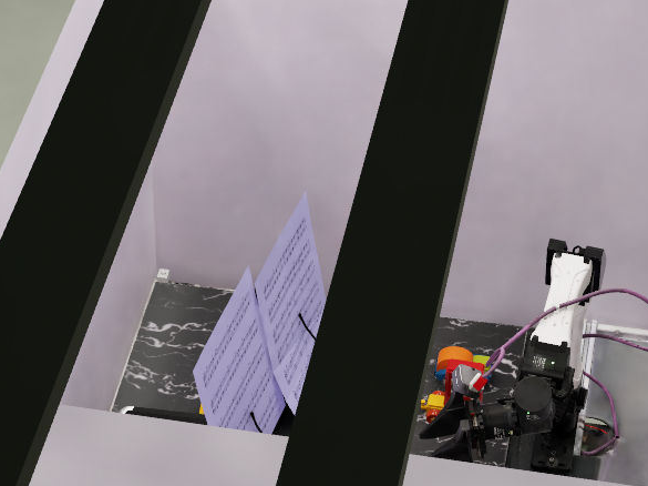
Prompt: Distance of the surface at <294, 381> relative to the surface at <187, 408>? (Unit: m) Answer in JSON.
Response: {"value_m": 0.67}

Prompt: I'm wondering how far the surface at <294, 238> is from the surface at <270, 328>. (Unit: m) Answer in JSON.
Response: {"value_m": 0.14}

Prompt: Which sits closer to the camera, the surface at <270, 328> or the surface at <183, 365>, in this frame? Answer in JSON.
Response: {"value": "surface at <270, 328>"}

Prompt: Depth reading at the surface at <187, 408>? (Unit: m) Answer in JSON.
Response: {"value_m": 4.12}

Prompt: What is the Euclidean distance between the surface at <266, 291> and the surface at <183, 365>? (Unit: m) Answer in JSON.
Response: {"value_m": 0.87}

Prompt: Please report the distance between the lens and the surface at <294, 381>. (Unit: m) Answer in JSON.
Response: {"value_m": 3.48}

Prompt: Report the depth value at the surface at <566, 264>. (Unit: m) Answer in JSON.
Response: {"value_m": 3.73}

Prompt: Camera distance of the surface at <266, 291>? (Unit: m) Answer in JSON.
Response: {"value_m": 3.36}

